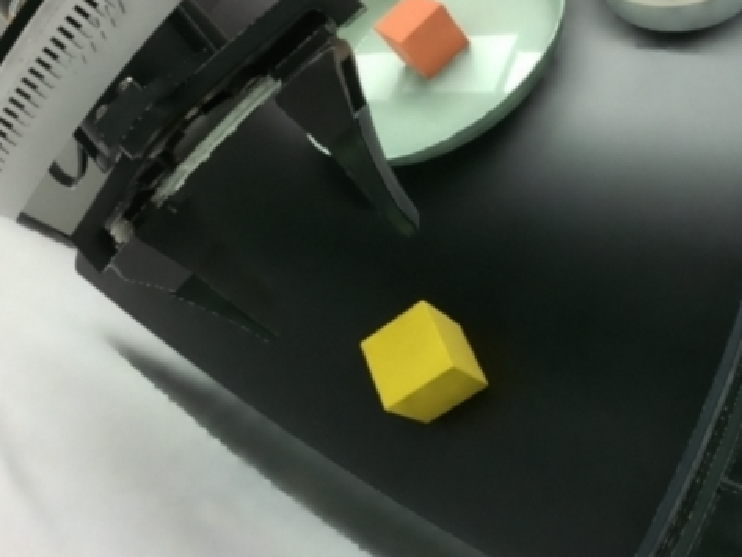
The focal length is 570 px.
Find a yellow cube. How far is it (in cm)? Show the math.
Location: (418, 371)
Endpoints: (393, 321), (448, 410)
Size in the image = √((448 - 393)² + (410 - 321)²) = 105 px
True size ≈ 4.6 cm
Depth = focal length · true size / size in the image = 570 · 4.6 / 105 = 25.0 cm
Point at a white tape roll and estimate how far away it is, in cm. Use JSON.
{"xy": [678, 10], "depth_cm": 24.3}
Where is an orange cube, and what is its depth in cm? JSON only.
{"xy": [429, 22], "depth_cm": 29.6}
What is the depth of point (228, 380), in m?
0.333
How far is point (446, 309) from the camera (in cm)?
27.3
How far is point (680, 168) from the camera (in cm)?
23.6
